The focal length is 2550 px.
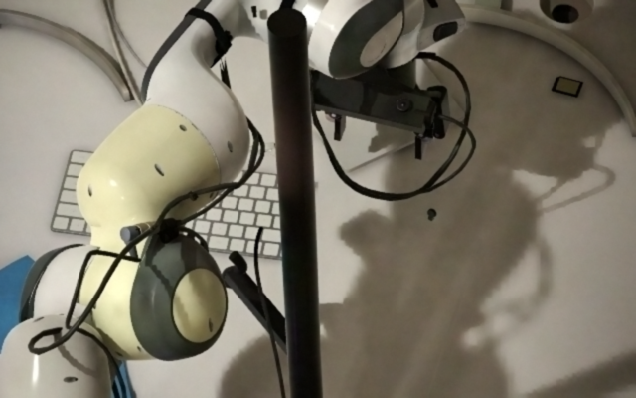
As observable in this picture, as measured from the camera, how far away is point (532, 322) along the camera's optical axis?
2.745 m

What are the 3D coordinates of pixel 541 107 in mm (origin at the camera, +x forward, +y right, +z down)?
(2938, 257, -105)

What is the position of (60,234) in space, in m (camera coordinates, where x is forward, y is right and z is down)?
(2.830, -0.286, 0.039)

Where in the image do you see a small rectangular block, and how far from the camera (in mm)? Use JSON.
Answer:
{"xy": [573, 85], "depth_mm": 2956}

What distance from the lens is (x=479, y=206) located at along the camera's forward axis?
9.343 ft

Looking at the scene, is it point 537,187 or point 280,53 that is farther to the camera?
point 537,187

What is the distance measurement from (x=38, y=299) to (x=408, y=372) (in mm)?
503

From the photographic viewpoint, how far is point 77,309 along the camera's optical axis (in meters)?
2.317

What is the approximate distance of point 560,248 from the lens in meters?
2.809

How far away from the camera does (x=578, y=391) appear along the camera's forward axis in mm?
2688

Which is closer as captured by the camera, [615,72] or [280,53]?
[280,53]

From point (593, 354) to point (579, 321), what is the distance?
0.148 ft

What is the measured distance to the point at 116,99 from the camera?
295.4 cm

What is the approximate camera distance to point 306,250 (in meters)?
2.273

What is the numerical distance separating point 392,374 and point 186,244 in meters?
0.464

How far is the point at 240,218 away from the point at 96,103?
0.806ft

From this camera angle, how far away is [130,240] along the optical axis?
2270mm

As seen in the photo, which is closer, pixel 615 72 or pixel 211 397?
pixel 211 397
